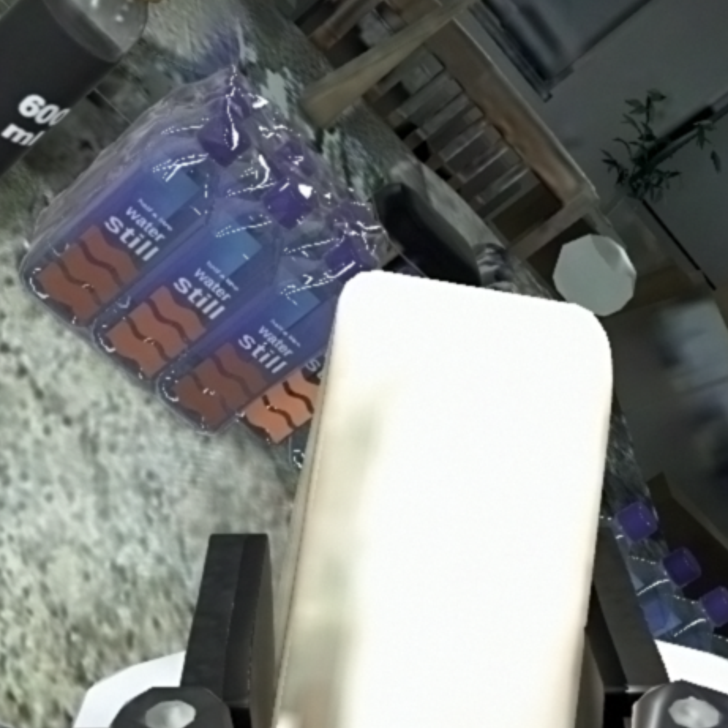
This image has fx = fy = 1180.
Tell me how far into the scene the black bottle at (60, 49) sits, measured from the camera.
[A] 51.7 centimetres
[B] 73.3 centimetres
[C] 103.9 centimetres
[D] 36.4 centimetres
[B] 73.3 centimetres
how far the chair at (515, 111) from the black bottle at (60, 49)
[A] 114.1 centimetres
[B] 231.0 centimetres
[A] 114.1 centimetres
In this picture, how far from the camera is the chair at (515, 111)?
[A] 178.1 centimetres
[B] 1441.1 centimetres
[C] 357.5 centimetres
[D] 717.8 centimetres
[A] 178.1 centimetres
